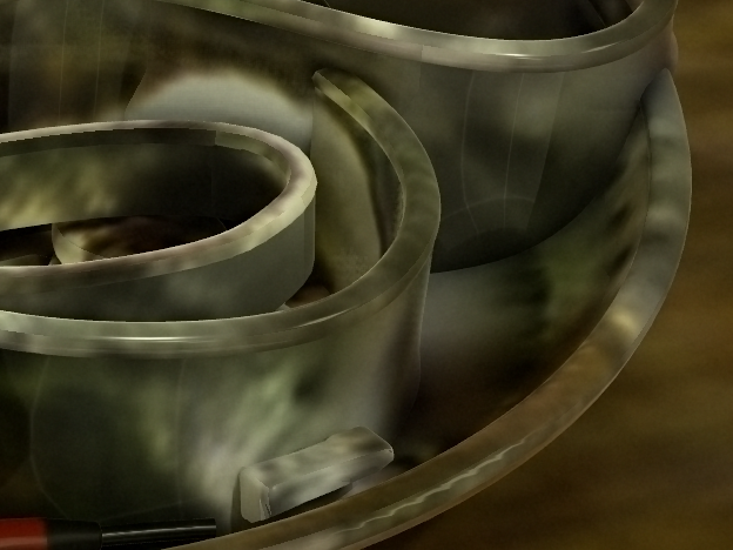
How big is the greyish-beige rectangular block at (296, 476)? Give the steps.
Real size ≈ 2.2 cm
Edge pixels: (240, 498), (388, 443)
Apparent size = sqrt((388 - 240)^2 + (498 - 443)^2) = 158 px
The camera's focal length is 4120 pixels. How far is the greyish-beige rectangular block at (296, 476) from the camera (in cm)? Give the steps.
Distance = focal length * real size / apparent size = 4120 * 2.2 / 158 = 57.4 cm
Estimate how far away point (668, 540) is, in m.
0.61
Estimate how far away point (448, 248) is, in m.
0.64
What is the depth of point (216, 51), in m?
0.64
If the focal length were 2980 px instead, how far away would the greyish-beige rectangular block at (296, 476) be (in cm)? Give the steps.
Distance = focal length * real size / apparent size = 2980 * 2.2 / 158 = 41.5 cm
